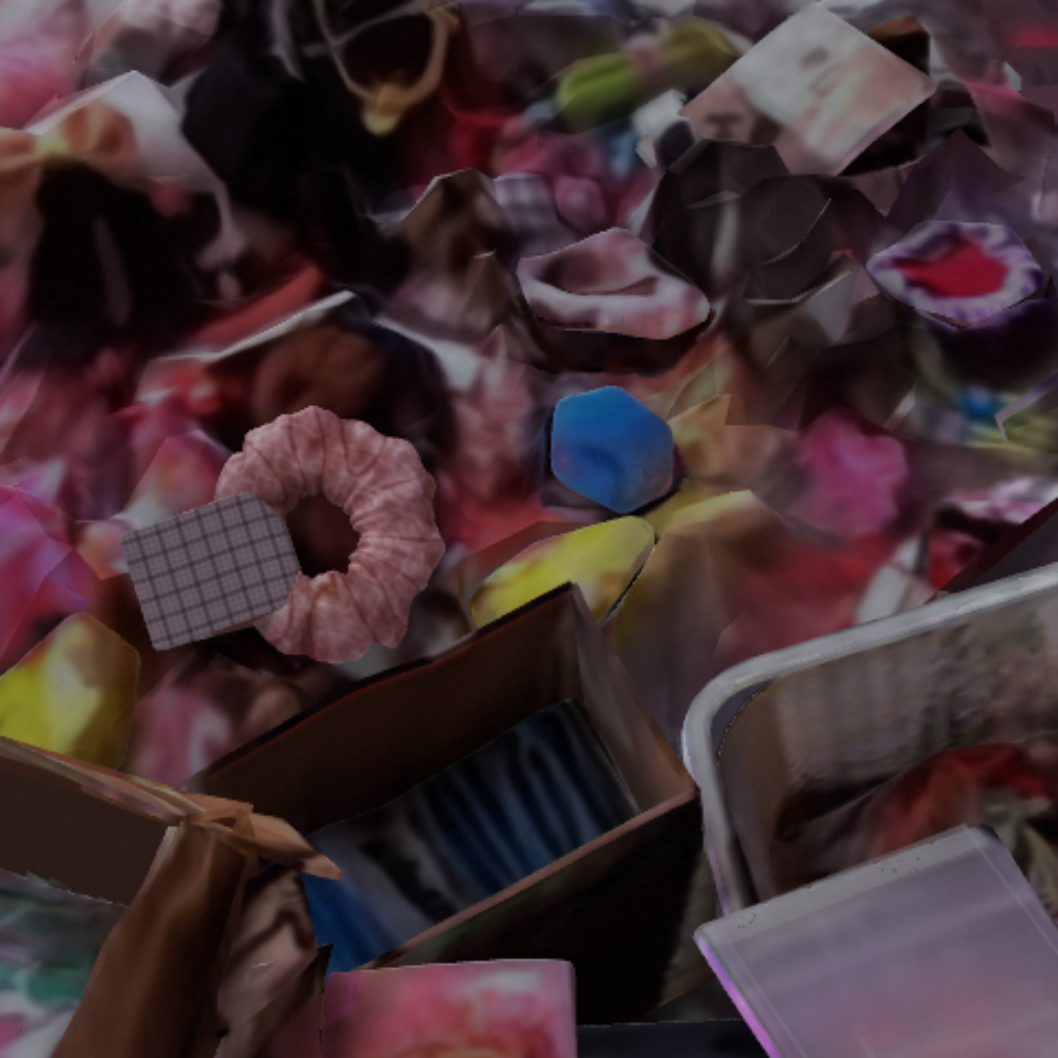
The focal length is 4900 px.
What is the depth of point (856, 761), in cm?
156.0
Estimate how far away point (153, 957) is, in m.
1.300
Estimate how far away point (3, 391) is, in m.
1.653
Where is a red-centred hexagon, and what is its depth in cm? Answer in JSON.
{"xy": [979, 263], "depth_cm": 169.0}
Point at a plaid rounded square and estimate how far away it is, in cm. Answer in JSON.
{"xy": [195, 589], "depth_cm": 161.4}
